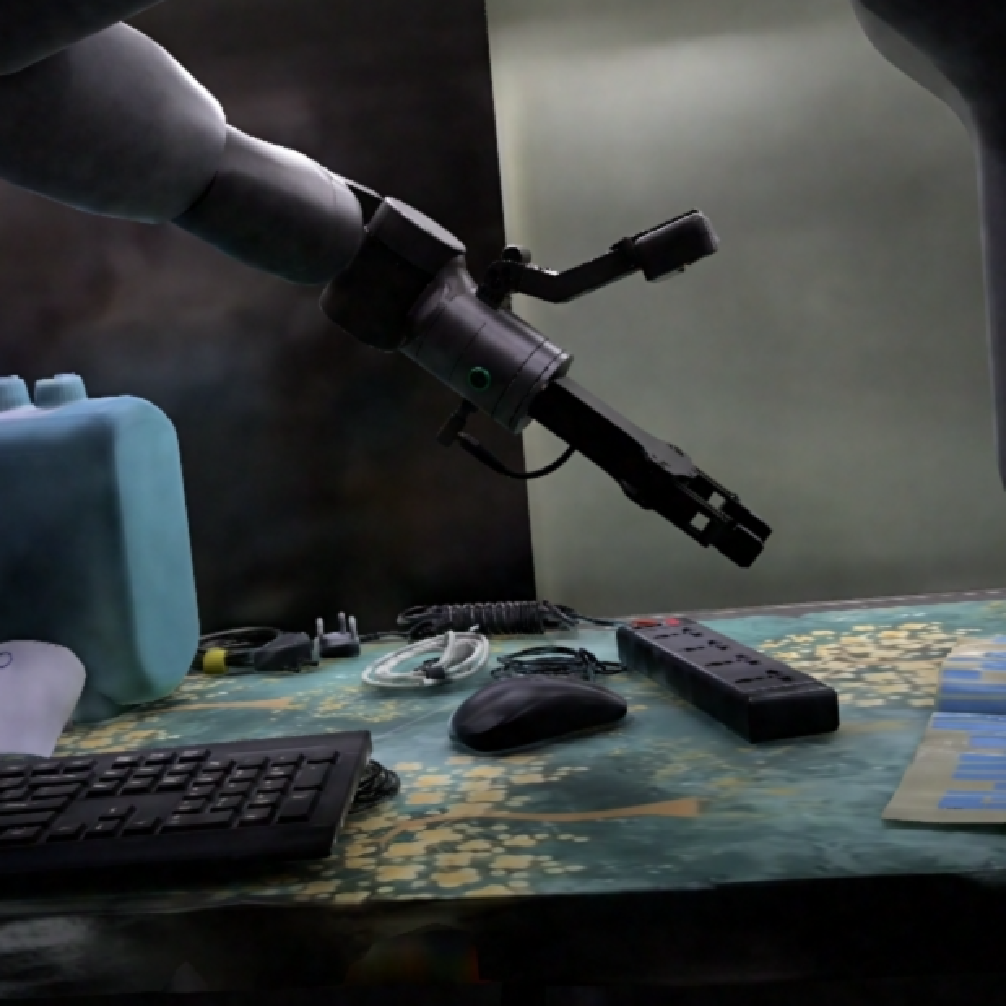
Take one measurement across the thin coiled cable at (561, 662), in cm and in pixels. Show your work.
True size ≈ 8.6 cm
Edge pixels: (499, 662), (627, 664)
Size in the image = sqrt((627 - 499)^2 + (664 - 662)^2) = 128 px
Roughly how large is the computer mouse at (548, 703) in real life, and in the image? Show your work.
True size ≈ 10.3 cm
Edge pixels: (446, 729), (609, 688)
Size in the image = sqrt((609 - 446)^2 + (729 - 688)^2) = 168 px
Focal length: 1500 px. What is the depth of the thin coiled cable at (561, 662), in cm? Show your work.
Depth = focal length * true size / size in the image = 1500 * 8.6 / 128 = 100.8 cm
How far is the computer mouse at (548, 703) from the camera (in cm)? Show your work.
Depth = focal length * true size / size in the image = 1500 * 10.3 / 168 = 92.0 cm
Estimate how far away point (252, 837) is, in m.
0.693
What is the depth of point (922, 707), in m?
0.861
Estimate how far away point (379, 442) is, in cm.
120.6
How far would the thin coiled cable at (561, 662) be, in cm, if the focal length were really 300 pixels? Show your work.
Depth = focal length * true size / size in the image = 300 * 8.6 / 128 = 20.2 cm
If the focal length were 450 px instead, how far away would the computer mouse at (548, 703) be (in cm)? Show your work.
Depth = focal length * true size / size in the image = 450 * 10.3 / 168 = 27.6 cm
